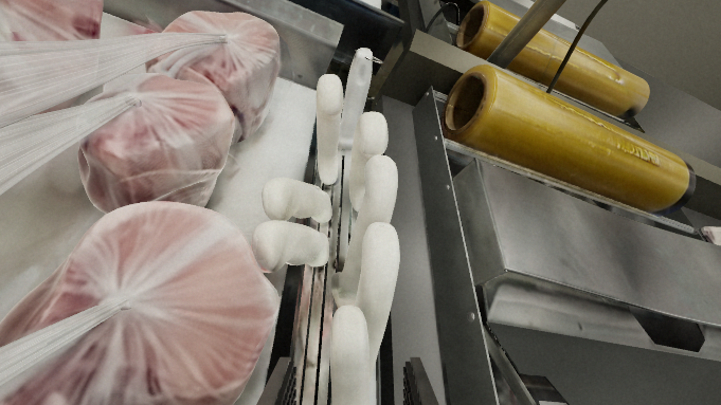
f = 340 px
**Please check if the fingers are aligned to the bagged pink chops at column 188, row 353 within 5 cm.**
Nope.

**In the gripper frame, what is the left/right and up/down move toward the yellow cling film roll at column 543, row 120 in centimetres? A rough figure will do. Digits only. Use signs: + is right and down.**
[+22, -14]

**How far is the yellow cling film roll at column 543, row 120 from me, looking through this camera in centimetres? A rough figure will do. Digits only.**
40

**Operator check: the point at column 510, row 126 left or right of TCP?**
right

